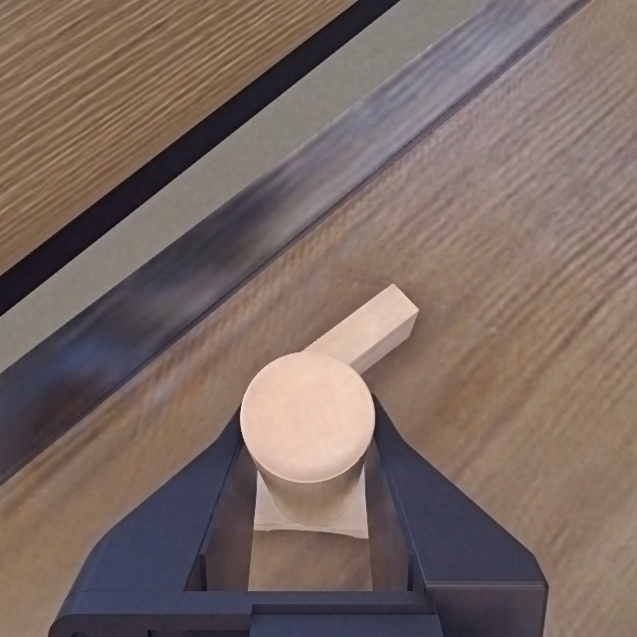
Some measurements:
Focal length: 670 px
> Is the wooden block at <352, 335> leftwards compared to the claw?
No
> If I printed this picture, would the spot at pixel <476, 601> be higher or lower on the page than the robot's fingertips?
Lower
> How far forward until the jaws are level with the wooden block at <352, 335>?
7.1 cm
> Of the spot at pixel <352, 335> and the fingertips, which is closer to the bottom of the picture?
The fingertips
